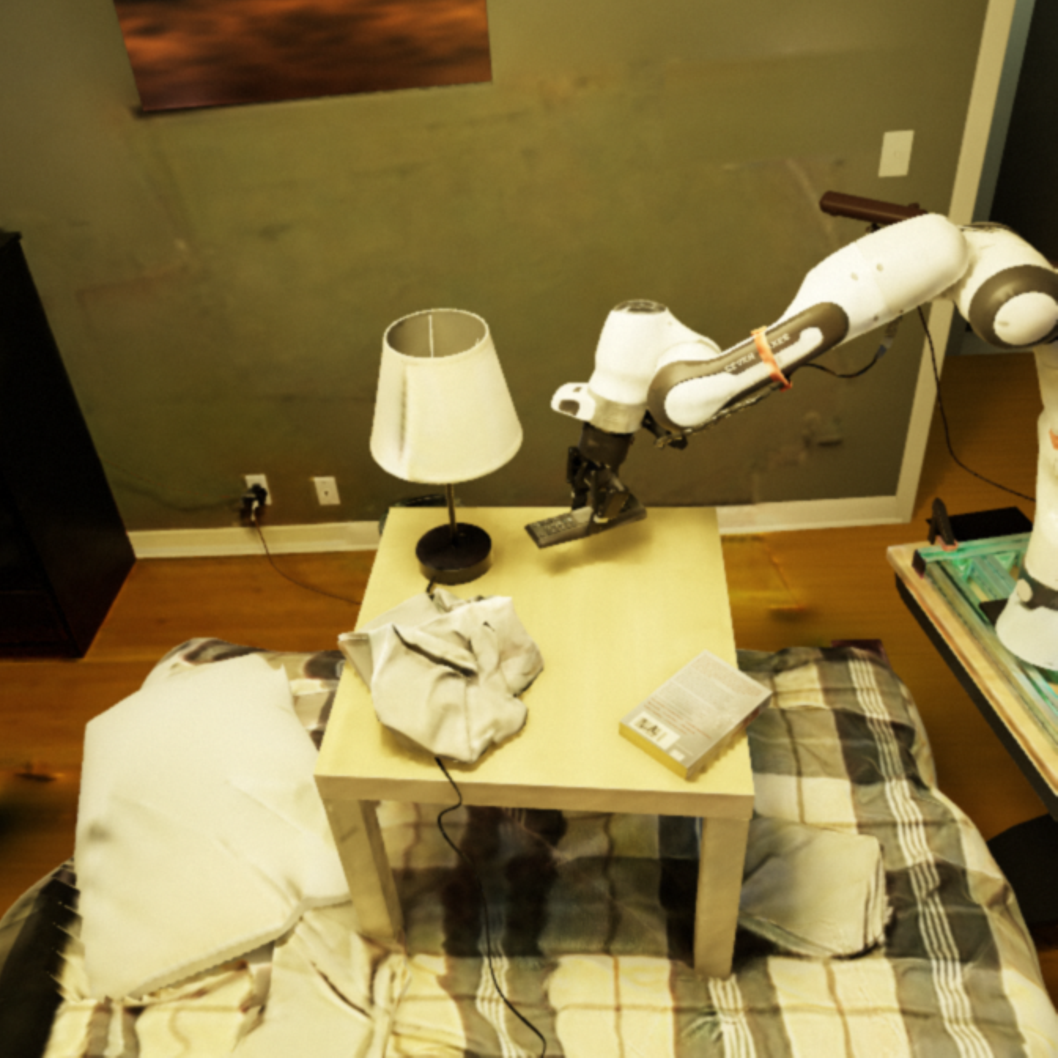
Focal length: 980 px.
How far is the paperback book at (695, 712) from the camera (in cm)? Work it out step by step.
True size ≈ 11.1 cm
Opposite edges: (666, 680), (725, 745)
Size in the image = √((725 − 666)² + (745 − 680)²) = 88 px
Distance from the camera = focal length × true size / size in the image = 980 × 11.1 / 88 = 123.6 cm
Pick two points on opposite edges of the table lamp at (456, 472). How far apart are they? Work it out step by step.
True size ≈ 41.9 cm
Opposite edges: (405, 316), (489, 569)
Size in the image = √((489 − 405)² + (569 − 316)²) = 267 px
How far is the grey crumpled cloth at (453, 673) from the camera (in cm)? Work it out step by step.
True size ≈ 23.2 cm
Opposite edges: (376, 715), (527, 634)
Size in the image = √((527 − 376)² + (715 − 634)²) = 171 px
Distance from the camera = focal length × true size / size in the image = 980 × 23.2 / 171 = 133.0 cm
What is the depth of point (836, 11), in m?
2.319
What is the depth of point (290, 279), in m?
2.810
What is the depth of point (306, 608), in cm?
309.9
